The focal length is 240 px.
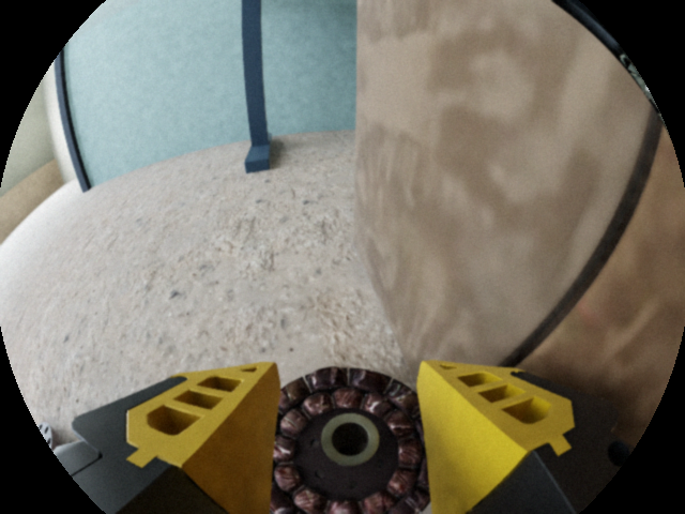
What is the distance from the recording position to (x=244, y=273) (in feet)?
1.018

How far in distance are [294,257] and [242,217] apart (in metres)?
0.168

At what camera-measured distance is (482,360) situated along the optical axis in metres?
0.106

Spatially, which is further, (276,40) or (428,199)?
(276,40)

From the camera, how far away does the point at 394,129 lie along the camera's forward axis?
0.160 m

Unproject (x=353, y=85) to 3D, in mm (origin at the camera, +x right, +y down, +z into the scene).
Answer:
(54, -827, 954)

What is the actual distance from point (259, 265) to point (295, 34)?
1.082 metres

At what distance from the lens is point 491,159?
0.270 ft

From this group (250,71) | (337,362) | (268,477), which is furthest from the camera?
(250,71)

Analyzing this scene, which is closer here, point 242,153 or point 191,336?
point 191,336

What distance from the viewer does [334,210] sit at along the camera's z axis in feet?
1.445

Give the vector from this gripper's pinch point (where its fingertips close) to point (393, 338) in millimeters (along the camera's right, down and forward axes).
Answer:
(50, 42, 156)

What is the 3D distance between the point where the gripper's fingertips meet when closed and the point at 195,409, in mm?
57

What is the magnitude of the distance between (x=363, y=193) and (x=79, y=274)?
595 millimetres

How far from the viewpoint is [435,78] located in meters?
0.099

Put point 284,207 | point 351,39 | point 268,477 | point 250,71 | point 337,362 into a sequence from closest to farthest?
point 268,477, point 337,362, point 284,207, point 250,71, point 351,39

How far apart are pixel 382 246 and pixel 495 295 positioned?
145mm

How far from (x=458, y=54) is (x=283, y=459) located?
25.1 centimetres

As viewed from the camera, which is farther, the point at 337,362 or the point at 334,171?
the point at 334,171

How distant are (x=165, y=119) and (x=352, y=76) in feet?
3.039

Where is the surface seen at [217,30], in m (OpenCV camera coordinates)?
(-0.546, -0.992, 0.614)

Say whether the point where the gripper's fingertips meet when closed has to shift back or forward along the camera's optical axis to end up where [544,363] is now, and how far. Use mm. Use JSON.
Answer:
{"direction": "back", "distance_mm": 19}

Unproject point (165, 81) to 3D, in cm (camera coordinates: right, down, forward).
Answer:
(-81.5, -80.5, 68.1)

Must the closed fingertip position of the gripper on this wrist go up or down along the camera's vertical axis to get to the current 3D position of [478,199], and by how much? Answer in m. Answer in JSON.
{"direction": "up", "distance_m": 0.069}

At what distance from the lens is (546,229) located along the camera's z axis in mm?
63

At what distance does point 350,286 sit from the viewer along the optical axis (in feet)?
0.968

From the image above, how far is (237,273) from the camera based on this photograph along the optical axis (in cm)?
31.0
